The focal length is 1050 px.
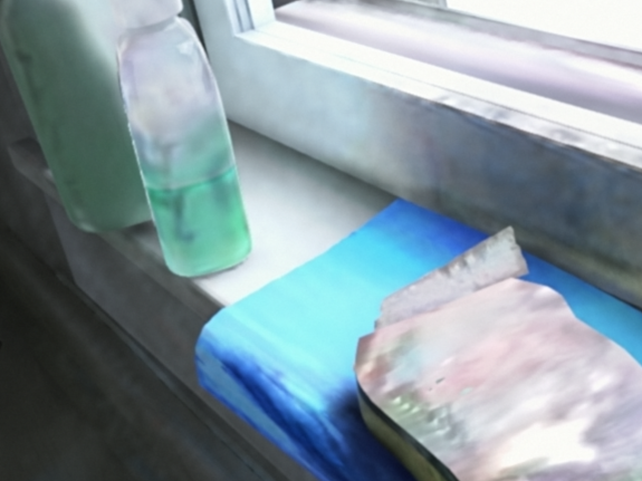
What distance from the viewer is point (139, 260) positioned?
0.51 meters

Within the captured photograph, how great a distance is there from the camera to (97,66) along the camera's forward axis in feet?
1.54

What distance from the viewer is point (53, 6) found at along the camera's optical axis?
1.485 ft

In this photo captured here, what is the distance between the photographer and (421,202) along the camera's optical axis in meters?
0.47

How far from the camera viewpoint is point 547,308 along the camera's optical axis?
1.111 ft

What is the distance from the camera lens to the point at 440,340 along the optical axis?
33.9 cm

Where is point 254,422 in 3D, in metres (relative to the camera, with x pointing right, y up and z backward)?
(-0.025, -0.067, -0.385)

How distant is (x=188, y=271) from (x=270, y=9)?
17.9 centimetres

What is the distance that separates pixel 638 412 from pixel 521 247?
0.14 metres

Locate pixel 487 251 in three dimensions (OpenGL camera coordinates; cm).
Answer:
(5.8, -0.4, -36.6)

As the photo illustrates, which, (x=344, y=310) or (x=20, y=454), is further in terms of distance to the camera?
(x=20, y=454)

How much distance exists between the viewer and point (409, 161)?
468mm

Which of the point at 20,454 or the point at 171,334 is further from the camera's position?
the point at 20,454

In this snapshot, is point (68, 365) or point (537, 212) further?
point (68, 365)

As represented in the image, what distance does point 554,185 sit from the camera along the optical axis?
1.277 ft

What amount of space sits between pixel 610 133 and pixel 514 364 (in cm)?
10.2

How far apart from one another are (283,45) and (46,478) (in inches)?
16.35
